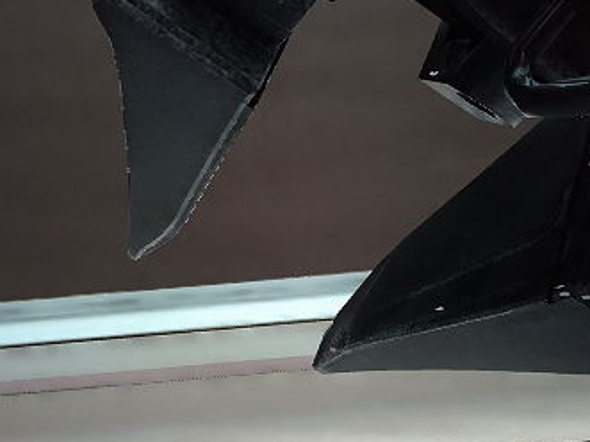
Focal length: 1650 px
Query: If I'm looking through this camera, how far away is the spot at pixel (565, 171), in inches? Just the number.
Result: 9.4
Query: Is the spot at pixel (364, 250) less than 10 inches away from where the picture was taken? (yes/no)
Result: No.
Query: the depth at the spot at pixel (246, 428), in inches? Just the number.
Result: 19.6
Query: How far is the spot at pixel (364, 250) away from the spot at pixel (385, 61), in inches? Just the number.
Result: 2.6
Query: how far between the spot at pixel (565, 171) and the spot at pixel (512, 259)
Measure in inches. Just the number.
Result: 0.6
